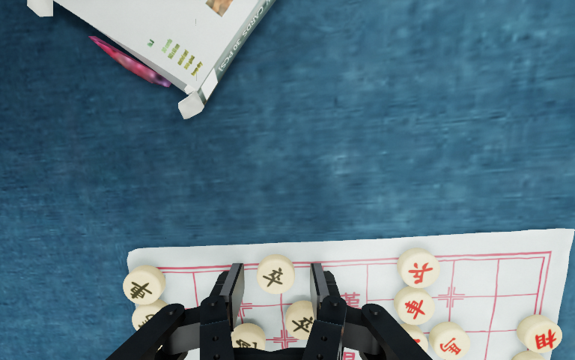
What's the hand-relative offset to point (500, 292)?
Right: 155 millimetres, down: 15 millimetres and forward: 9 millimetres
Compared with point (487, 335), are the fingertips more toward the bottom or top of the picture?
Top
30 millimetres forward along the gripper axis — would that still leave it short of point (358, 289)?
No
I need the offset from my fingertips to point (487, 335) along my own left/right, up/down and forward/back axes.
Right: 153 millimetres, down: 52 millimetres and forward: 11 millimetres
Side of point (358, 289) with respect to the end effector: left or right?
Right
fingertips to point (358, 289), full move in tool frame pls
Right: 56 millimetres, down: 14 millimetres and forward: 11 millimetres
